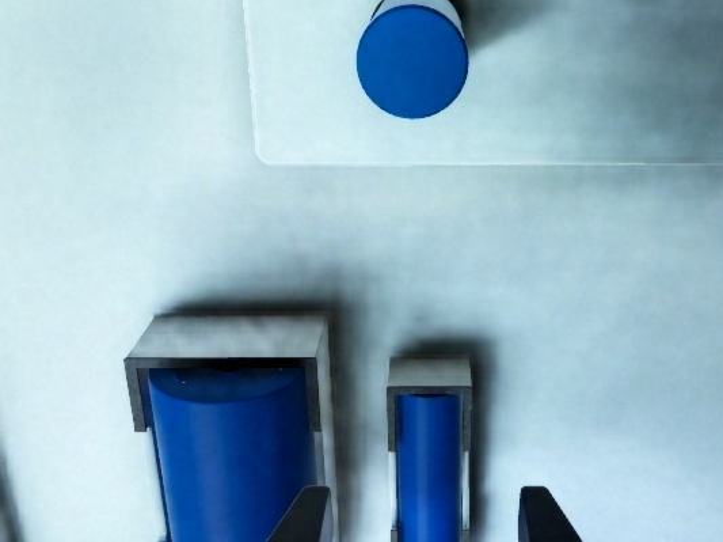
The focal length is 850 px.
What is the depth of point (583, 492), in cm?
21.0
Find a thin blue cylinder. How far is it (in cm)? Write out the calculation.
Location: (418, 493)
Edge pixels: (398, 467), (460, 467)
Apparent span = 460 − 398 = 62 px
Actual span ≈ 1.4 cm
Depth = focal length × actual span ÷ apparent span = 850 × 1.4 ÷ 62 = 19.2 cm
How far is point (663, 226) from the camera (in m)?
0.184
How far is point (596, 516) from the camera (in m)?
0.213
